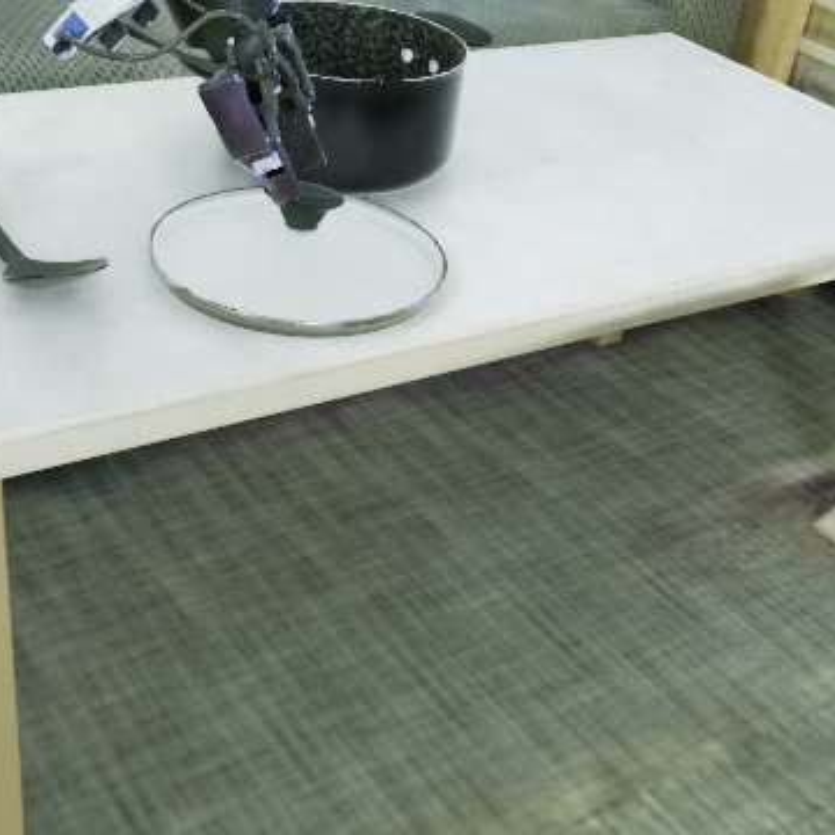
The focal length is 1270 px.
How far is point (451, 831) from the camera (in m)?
1.105
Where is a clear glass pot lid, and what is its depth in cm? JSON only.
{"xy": [274, 288], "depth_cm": 91.3}
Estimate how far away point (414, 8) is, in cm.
165.3
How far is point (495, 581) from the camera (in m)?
1.389
